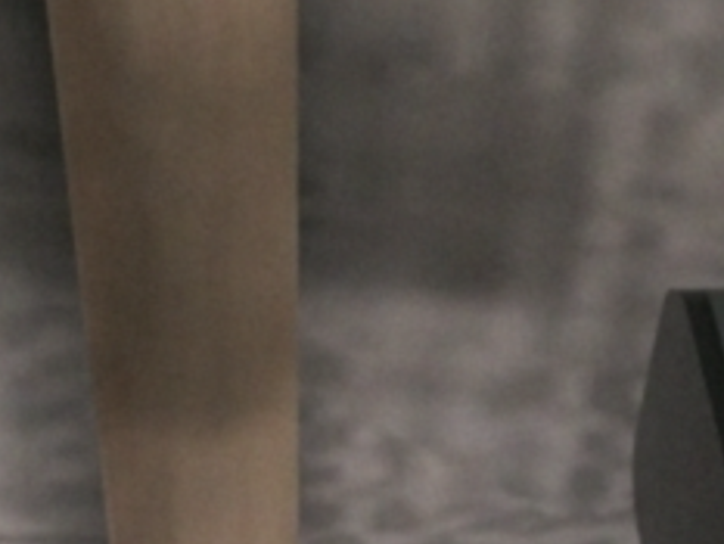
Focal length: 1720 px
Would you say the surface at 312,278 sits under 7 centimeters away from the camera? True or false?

False

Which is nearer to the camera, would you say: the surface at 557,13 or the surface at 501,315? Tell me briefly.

The surface at 557,13, by the look of it.

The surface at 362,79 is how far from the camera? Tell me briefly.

Approximately 11.5 centimeters.

